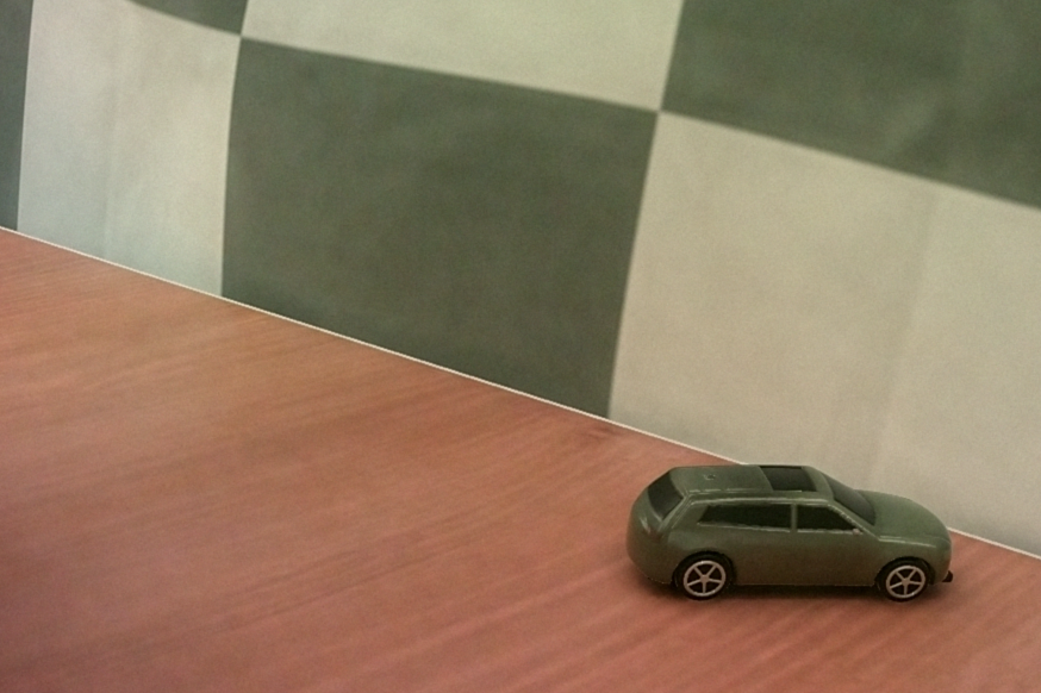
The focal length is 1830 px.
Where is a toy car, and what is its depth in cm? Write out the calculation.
Location: (720, 537)
Edge pixels: (625, 532), (949, 534)
Apparent span = sqrt((949 - 625)**2 + (534 - 532)**2) = 324 px
True span ~ 6.7 cm
Distance from the camera = focal length * true span / apparent span = 1830 * 6.7 / 324 = 37.8 cm
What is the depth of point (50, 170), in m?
0.657
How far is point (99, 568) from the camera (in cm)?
35.6
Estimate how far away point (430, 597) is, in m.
0.358
